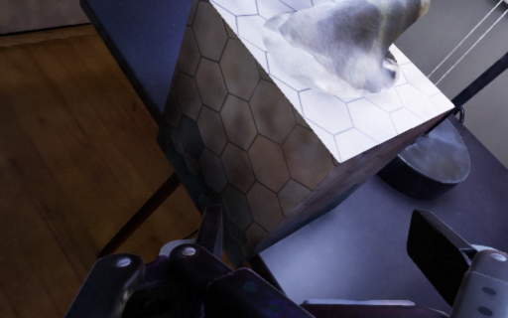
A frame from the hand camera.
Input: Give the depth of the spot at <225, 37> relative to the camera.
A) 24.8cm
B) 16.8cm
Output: B)
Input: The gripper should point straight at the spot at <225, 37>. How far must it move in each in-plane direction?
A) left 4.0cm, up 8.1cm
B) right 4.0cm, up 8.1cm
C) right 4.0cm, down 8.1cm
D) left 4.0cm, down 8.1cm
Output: A)
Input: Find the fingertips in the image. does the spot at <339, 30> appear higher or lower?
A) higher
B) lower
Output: A)
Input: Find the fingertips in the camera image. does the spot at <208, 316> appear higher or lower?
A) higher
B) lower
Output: B)
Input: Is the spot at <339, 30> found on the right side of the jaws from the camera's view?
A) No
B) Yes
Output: B)
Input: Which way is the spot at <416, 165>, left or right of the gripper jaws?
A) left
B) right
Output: B)
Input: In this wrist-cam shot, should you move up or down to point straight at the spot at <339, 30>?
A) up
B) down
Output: A)
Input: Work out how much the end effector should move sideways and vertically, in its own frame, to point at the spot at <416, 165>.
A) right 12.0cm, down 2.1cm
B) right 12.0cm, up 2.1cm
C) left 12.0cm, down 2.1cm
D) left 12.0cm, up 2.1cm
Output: A)
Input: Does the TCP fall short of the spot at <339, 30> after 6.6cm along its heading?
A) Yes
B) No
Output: B)
